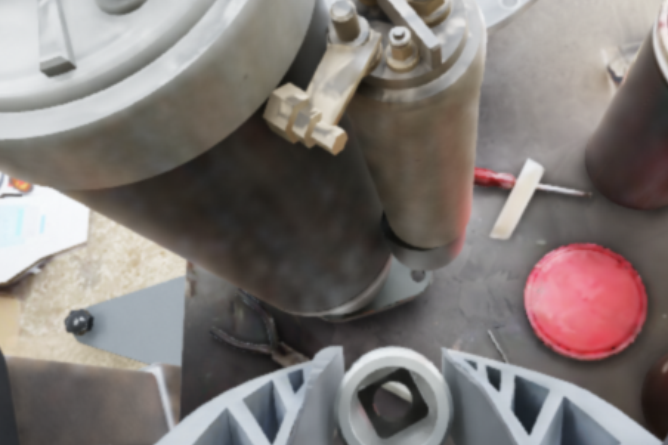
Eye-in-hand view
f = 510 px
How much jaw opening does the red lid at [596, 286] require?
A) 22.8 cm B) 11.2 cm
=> B
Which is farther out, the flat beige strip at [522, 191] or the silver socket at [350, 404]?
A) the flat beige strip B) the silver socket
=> A
